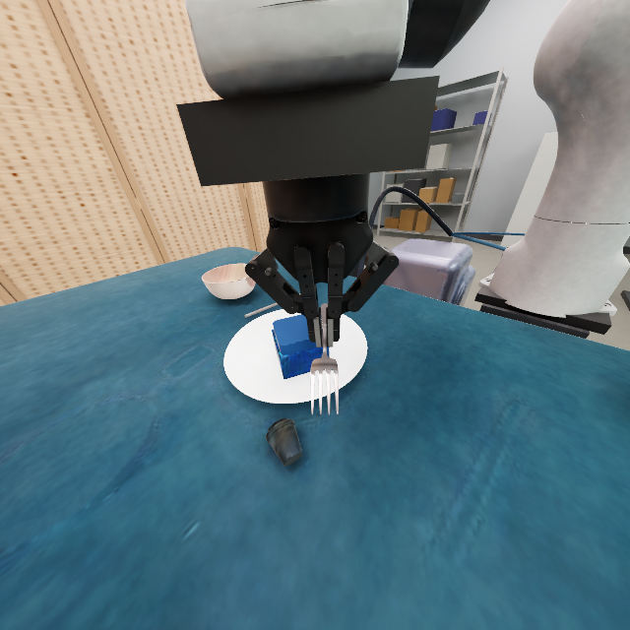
A string stretched from the silver fork at (324, 365) to the point at (606, 5) would measure 17.7 in.
A string stretched from the point at (621, 259) to the point at (266, 431) would measure 21.5 in.
A string stretched from the point at (603, 2) to the point at (114, 30) would measure 51.5 in.
